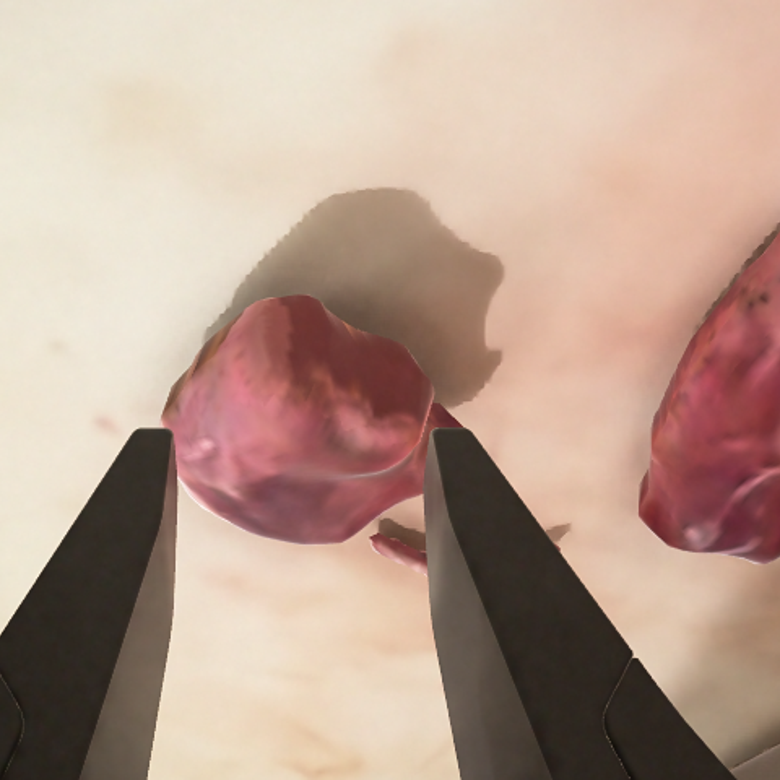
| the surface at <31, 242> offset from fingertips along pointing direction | 75 millimetres. |
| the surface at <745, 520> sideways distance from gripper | Right: 84 millimetres. |
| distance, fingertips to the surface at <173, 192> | 82 millimetres. |
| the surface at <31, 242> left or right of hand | Left. |
